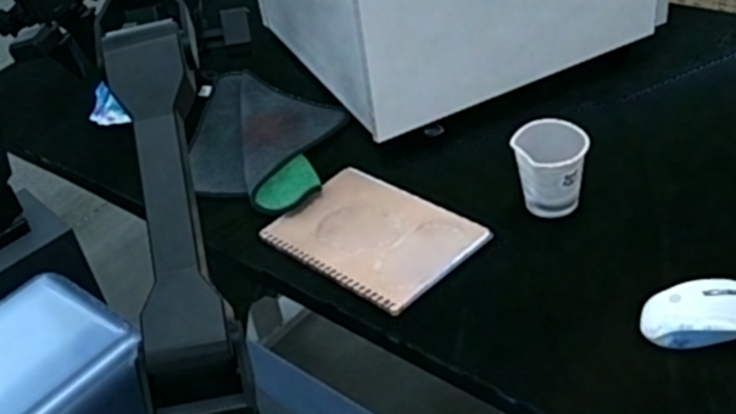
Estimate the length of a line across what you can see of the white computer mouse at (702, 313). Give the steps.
True size ≈ 5.5 cm
Endpoints: (696, 281), (708, 344)
Size in pixels = √((708 - 696)² + (344 - 281)²) = 64 px
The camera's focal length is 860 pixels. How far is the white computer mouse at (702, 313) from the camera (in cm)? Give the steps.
Depth = focal length × true size / size in pixels = 860 × 5.5 / 64 = 73.9 cm
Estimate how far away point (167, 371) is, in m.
0.667
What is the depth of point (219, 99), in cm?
121.2
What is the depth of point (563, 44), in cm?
100.6
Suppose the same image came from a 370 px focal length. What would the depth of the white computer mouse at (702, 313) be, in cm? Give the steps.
Depth = focal length × true size / size in pixels = 370 × 5.5 / 64 = 31.8 cm
